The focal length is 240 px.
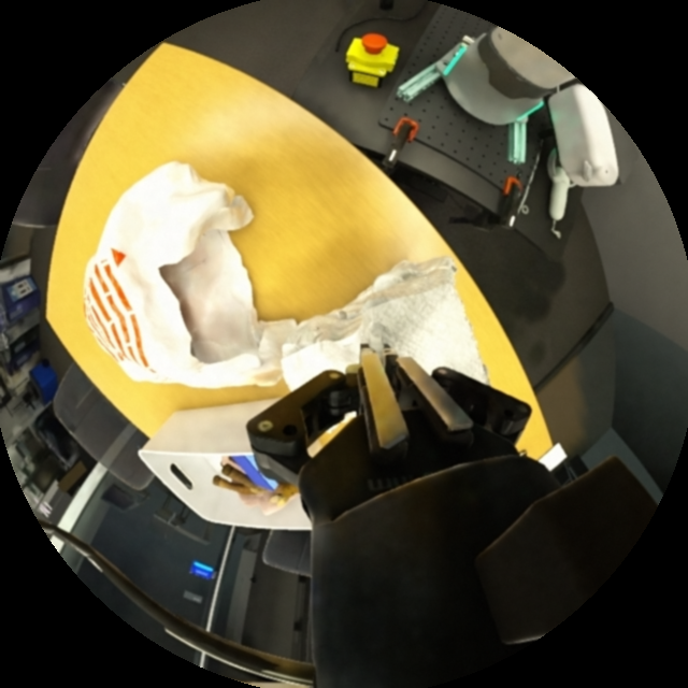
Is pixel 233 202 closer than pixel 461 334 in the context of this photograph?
No

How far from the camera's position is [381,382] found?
0.328ft

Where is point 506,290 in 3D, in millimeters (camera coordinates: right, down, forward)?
(1084, -354, 1346)

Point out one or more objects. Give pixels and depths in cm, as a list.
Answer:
- brown plush toy [218, 482]: 44.9 cm
- white plastic bag [174, 294]: 37.1 cm
- stop button [370, 74]: 21.3 cm

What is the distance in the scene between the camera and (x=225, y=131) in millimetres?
256

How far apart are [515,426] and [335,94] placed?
505 mm

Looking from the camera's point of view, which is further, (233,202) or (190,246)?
(233,202)

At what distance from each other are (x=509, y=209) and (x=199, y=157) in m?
0.535

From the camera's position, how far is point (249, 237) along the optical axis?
33.9 centimetres

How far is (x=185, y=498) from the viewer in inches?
17.29

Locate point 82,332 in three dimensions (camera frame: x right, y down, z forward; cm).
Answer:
(-74.9, -3.2, 40.6)

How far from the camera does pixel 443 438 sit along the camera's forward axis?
0.074m

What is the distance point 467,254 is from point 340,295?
1238 millimetres

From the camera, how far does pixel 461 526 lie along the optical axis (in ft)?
0.094

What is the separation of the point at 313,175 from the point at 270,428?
1.168 feet

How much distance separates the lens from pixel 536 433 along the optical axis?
1.791 feet

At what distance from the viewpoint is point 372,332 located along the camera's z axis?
0.164 meters

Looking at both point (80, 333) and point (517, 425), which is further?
point (80, 333)
